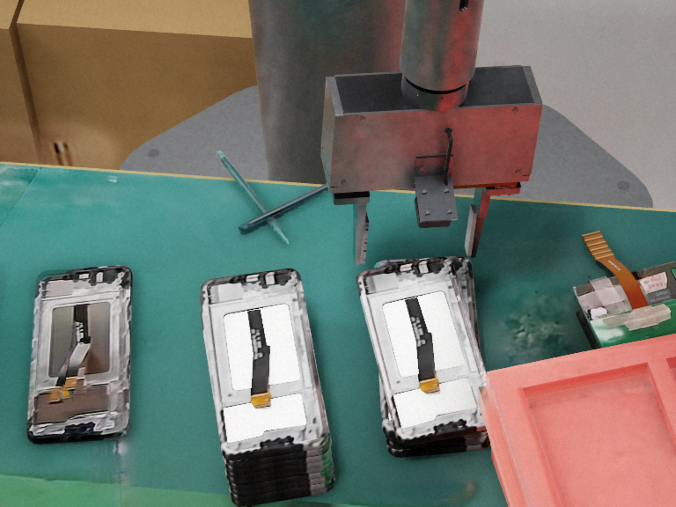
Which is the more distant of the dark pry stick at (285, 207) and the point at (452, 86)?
dark pry stick at (285, 207)
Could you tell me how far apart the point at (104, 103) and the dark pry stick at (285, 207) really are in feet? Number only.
2.7
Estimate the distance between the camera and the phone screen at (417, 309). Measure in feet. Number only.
5.3
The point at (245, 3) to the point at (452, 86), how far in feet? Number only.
3.3
